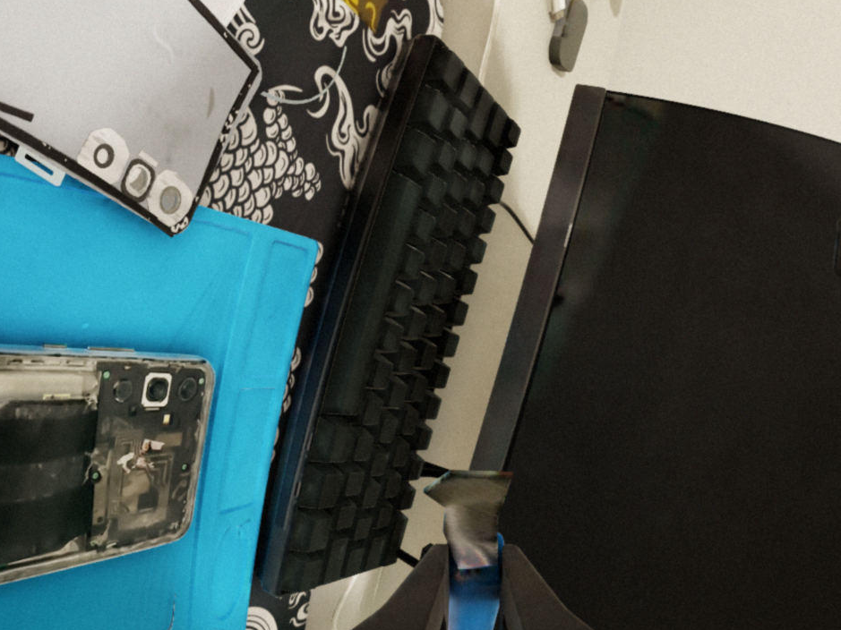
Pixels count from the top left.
Does the direction the gripper faces take it within 2 centimeters of the black keyboard at 374,294?
Answer:
No.
how far do the fingers have to go forward to get to the black keyboard at 374,294
I need it in centimetres. A rough figure will do. Use a full sentence.
Answer:
For the fingertips to be even with the black keyboard at 374,294, the arm must advance 16 centimeters.
